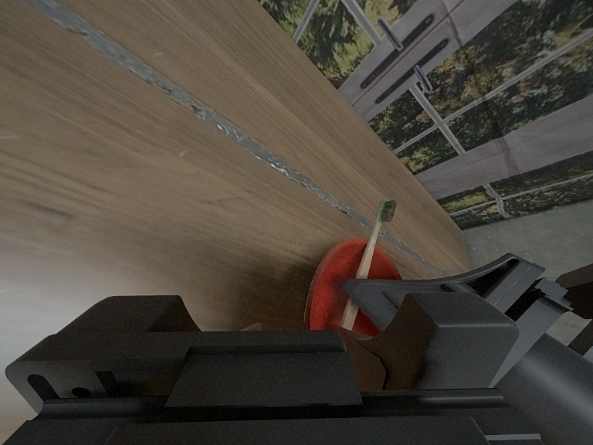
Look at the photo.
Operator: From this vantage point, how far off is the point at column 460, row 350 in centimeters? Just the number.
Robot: 4
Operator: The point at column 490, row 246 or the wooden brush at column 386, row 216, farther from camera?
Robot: point at column 490, row 246
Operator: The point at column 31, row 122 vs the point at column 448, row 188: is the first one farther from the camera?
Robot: no
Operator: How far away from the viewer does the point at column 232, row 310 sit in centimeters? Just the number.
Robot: 15
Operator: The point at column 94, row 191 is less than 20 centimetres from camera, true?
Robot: yes
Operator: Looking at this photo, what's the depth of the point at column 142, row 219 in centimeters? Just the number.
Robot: 13
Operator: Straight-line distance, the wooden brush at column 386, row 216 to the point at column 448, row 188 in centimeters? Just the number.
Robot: 52
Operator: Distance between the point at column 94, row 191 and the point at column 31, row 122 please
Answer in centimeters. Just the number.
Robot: 5
